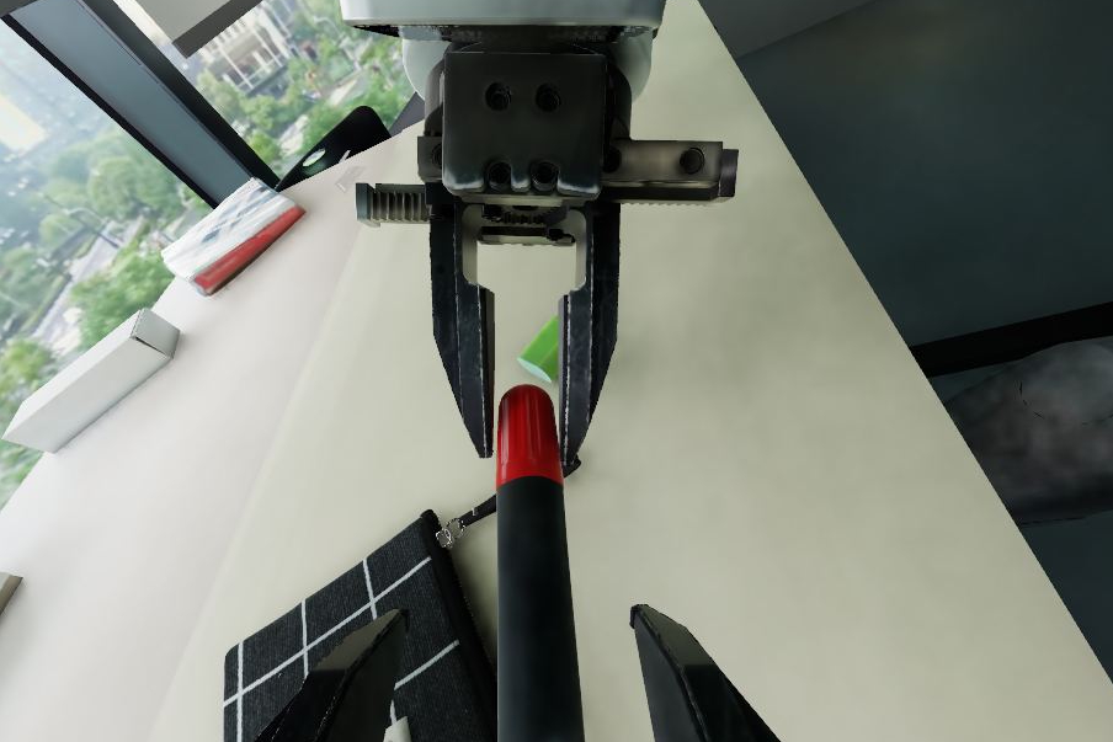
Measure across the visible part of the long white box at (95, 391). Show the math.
Real size ~ 7.0 cm
Edges: (72, 362), (110, 409)
Size in pixels = sqrt((110 - 72)**2 + (409 - 362)**2) = 60 px
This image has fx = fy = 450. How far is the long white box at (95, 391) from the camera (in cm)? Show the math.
Distance from the camera = focal length * real size / size in pixels = 450 * 7.0 / 60 = 52.5 cm
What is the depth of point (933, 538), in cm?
15.4
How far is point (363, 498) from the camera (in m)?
0.273
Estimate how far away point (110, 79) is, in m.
0.927
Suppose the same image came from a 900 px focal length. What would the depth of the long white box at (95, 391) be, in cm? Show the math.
Distance from the camera = focal length * real size / size in pixels = 900 * 7.0 / 60 = 105.0 cm
